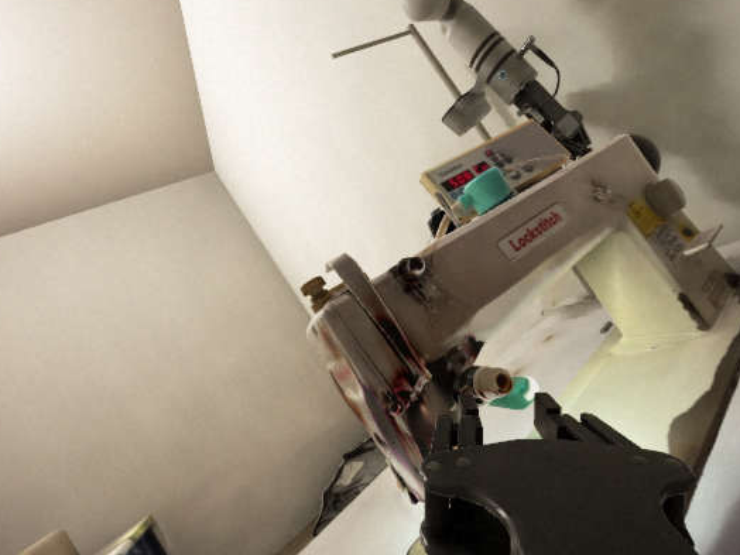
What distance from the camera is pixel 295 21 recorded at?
1.09 meters

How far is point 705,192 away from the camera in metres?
0.44

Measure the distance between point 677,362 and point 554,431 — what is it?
0.26 m

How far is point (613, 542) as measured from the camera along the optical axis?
0.08m

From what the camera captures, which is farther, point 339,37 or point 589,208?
point 339,37

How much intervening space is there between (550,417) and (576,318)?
49.6cm

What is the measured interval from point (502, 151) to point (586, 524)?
39.8 centimetres

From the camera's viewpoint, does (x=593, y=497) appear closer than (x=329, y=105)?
Yes

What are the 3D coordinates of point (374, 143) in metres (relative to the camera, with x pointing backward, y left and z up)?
(-1.054, -0.026, 0.397)

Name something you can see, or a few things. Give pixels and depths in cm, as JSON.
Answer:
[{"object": "stitch length dial", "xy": [665, 198], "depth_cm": 34.2}, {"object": "tension knob", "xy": [485, 386], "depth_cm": 20.3}, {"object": "thread stand", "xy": [434, 62], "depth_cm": 67.2}]

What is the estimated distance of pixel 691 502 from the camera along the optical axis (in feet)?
0.61

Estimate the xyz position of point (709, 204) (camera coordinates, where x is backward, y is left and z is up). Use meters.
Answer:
(-0.439, -0.483, 0.104)

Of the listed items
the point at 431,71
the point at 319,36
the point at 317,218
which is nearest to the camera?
the point at 431,71

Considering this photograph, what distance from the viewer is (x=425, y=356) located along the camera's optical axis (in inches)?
8.94

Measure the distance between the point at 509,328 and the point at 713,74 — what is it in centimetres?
69.6

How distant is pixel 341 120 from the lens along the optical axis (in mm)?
1149

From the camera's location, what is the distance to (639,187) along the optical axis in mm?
363

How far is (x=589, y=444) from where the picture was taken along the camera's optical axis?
0.12m
